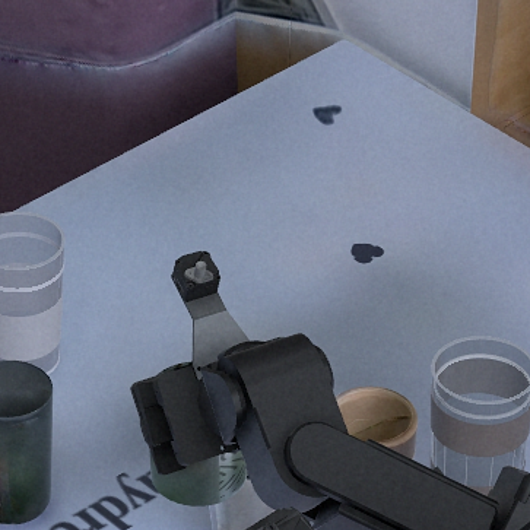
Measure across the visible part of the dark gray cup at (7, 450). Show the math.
Actual span ≈ 12.7 cm
Edge pixels: (7, 360), (7, 525)
Apparent span = 525 - 360 = 165 px
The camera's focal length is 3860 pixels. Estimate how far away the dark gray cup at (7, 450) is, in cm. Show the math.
Depth = focal length · actual span / apparent span = 3860 · 12.7 / 165 = 297.1 cm
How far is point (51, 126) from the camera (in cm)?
366.6
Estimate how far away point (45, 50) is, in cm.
362.0
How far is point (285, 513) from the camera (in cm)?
217.7
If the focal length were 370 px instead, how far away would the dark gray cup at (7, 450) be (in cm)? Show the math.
Depth = focal length · actual span / apparent span = 370 · 12.7 / 165 = 28.5 cm
